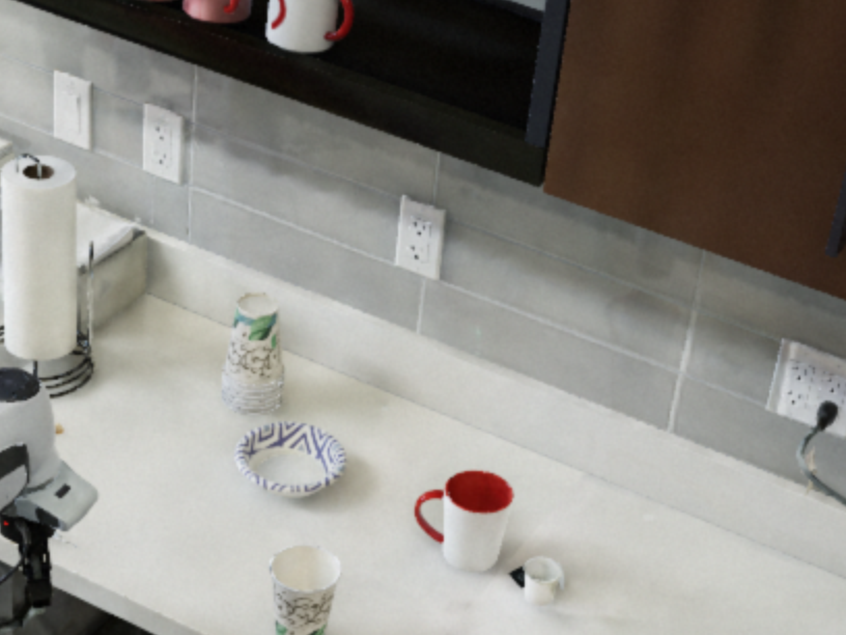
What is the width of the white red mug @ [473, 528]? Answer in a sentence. The real-world width of the white red mug @ [473, 528] is close to 0.4 feet.
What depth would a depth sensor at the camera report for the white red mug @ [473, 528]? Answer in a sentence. Along the camera's viewing axis, the white red mug @ [473, 528] is 8.6 feet out.
